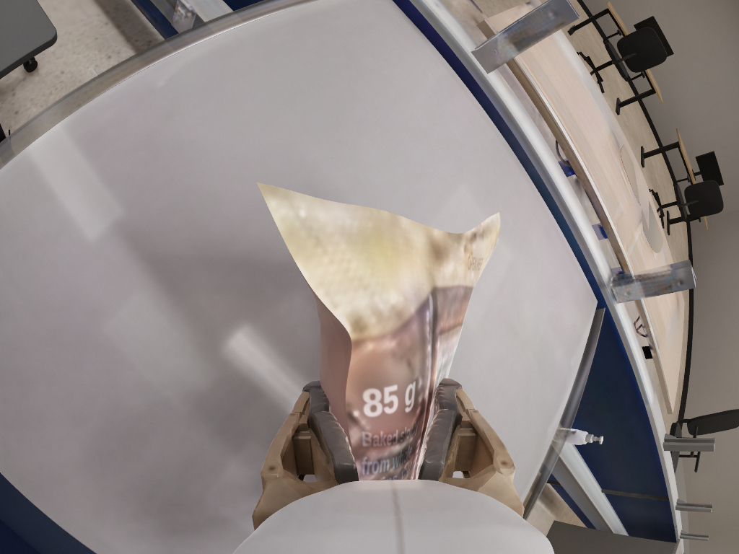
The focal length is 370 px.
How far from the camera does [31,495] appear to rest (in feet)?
0.455

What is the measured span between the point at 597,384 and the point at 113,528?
1.151 m

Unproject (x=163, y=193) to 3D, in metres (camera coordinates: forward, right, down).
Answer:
(0.227, -0.142, -0.058)

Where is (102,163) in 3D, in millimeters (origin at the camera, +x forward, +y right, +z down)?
(204, -184, -78)

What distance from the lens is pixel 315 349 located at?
0.273m

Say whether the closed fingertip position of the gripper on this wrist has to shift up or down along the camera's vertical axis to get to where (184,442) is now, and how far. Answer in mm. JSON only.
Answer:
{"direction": "down", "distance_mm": 39}

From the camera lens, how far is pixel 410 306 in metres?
0.154

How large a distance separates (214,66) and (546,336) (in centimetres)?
48.1

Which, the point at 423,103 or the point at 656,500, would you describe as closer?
the point at 423,103

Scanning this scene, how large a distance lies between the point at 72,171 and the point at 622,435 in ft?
4.921

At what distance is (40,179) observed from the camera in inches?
6.93

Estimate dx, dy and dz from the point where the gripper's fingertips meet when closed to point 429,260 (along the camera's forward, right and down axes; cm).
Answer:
(-3.1, 2.1, -7.7)

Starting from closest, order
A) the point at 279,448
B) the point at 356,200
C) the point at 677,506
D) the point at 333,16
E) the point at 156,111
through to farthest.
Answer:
the point at 279,448 → the point at 156,111 → the point at 356,200 → the point at 333,16 → the point at 677,506

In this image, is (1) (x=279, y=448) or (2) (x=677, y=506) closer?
(1) (x=279, y=448)

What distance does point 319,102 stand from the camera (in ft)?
1.020

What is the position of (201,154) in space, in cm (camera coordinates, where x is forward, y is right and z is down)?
(24.6, -12.4, -9.1)

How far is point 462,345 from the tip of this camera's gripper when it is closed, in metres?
0.178

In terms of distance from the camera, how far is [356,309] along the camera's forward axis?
138mm

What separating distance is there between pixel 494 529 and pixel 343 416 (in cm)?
8.5

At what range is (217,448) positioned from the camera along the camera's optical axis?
8.65 inches

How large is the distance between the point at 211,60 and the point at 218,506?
34.6cm

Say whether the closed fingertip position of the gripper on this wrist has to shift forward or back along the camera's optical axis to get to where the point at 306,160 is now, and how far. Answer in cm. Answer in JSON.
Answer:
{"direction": "forward", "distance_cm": 9.3}

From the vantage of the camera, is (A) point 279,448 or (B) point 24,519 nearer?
(A) point 279,448

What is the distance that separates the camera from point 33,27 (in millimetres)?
330

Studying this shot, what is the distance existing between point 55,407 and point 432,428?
223mm

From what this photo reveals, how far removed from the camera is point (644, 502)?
48.85 inches

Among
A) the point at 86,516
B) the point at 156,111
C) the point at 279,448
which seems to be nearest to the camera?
the point at 279,448
